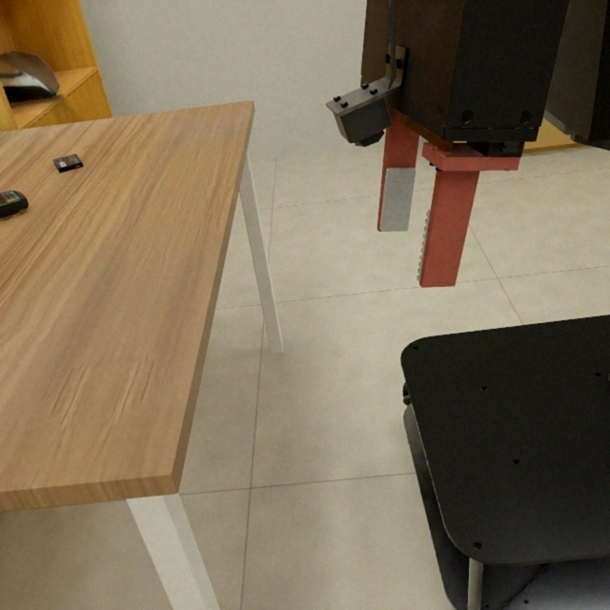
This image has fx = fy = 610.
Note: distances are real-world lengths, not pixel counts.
| spatial distance point (x=8, y=550) to point (x=464, y=61) | 1.51 m. |
| nearer of point (x=575, y=436) and point (x=246, y=520) | Point (x=575, y=436). |
| measured depth of point (x=545, y=409) | 1.11 m. |
| farthest of point (x=464, y=61) and point (x=8, y=550) | Point (x=8, y=550). |
| depth of point (x=76, y=582) | 1.29 m. |
| point (x=507, y=288) camera distance | 2.01 m. |
